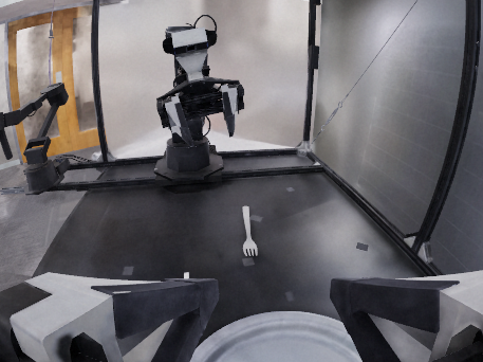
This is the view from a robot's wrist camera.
Q1. depth from camera for the white fork at pixel column 248, row 246
Reply in plain English.
A1. Around 17.5 in.

Q2. What is the two-direction offset between the gripper axis and pixel column 239, row 300? Reply in plain English.
A2. Move the gripper 1.8 in left and 5.3 in down.

Q3. How far off are the gripper fingertips from pixel column 298, row 259? Reply in plain English.
A3. 13.0 in away.

